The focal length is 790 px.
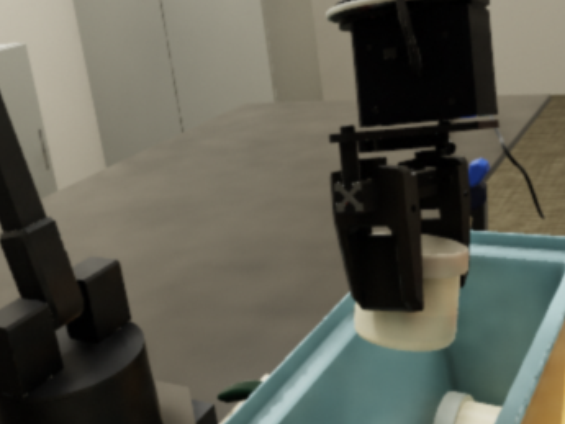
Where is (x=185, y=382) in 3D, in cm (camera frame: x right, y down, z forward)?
(-8.5, 14.8, 69.7)

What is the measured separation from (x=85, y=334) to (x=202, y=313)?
0.30 metres

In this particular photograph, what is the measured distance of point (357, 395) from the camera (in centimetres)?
38.7

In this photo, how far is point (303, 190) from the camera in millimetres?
1169

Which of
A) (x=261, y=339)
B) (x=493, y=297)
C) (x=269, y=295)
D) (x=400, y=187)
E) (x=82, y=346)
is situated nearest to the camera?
(x=400, y=187)

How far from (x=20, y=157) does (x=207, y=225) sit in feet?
1.98

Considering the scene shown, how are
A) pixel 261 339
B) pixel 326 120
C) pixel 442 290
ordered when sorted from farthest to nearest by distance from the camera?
pixel 326 120 → pixel 261 339 → pixel 442 290

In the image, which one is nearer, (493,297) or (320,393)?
(320,393)

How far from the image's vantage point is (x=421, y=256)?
0.961 ft

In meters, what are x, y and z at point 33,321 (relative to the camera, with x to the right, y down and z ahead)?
(-0.149, 0.066, 0.472)

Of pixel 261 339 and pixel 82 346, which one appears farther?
pixel 261 339

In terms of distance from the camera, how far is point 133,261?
0.99 meters

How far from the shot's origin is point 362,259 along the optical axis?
300 millimetres

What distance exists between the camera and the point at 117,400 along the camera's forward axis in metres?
0.49

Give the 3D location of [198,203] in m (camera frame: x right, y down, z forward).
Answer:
(-0.124, -0.012, 1.175)

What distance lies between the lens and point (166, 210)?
1.17m

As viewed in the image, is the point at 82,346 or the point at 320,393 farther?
the point at 82,346

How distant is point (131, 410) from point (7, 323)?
0.316 ft

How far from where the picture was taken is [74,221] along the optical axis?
117.1 cm

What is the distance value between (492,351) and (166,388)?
0.791ft

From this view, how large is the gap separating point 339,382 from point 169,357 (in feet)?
1.30

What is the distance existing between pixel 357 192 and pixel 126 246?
80.5 cm

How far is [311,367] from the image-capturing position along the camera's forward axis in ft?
1.19
